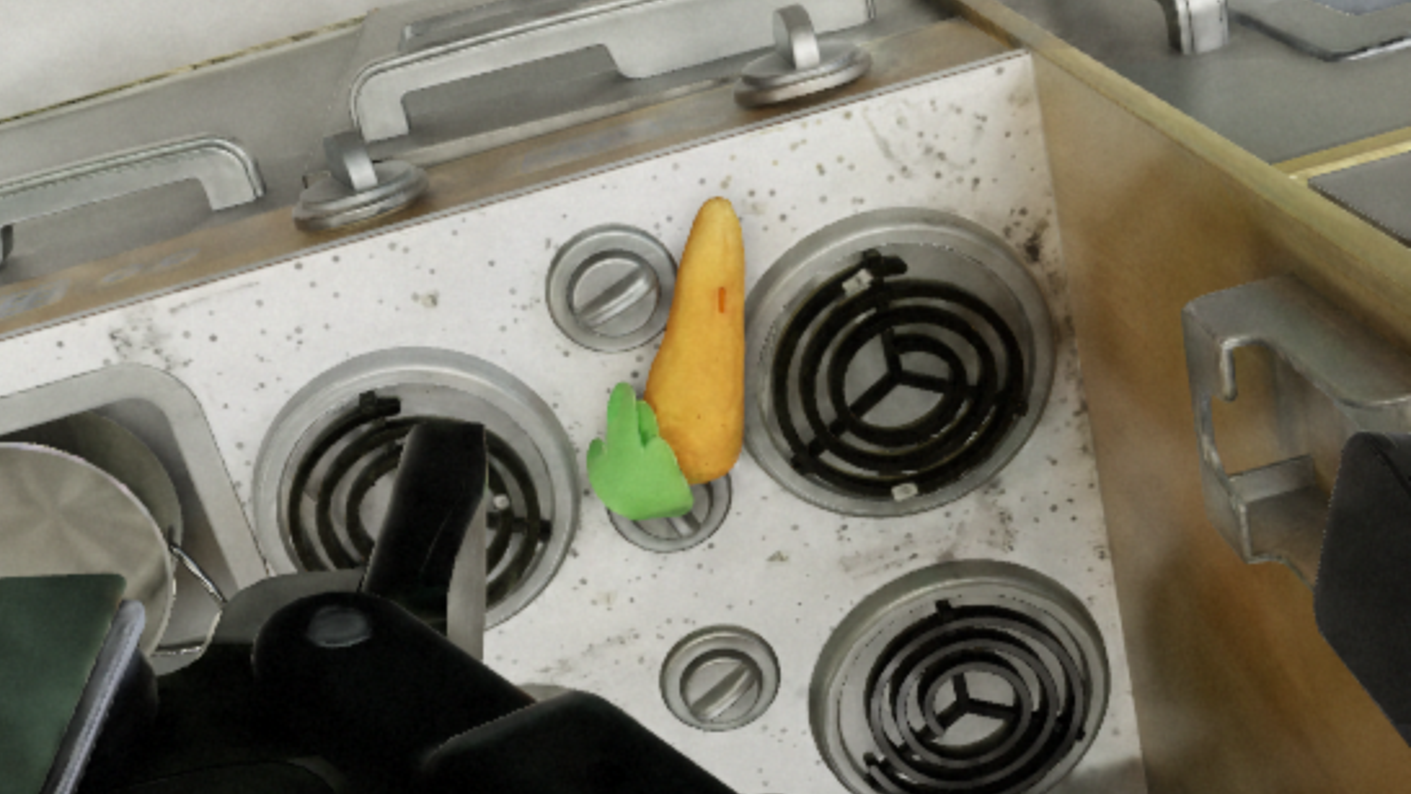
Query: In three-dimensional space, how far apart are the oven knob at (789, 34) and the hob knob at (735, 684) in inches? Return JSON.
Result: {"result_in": 10.8}
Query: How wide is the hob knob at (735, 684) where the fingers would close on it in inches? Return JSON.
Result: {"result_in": 1.4}
